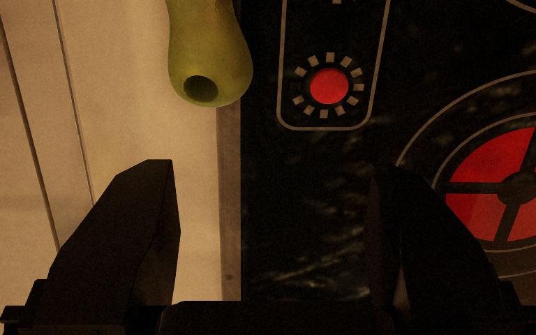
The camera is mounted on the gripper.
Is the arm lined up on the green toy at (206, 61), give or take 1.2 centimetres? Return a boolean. False
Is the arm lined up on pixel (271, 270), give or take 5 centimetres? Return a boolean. False
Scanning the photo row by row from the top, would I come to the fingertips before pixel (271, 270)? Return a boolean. True.
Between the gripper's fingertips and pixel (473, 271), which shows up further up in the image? The gripper's fingertips are further up in the image.
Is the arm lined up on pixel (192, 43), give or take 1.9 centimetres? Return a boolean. False
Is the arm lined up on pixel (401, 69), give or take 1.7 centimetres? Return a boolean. False
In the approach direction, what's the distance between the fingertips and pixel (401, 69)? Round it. Approximately 2 inches.
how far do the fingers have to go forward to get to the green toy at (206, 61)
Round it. Approximately 1 inch.
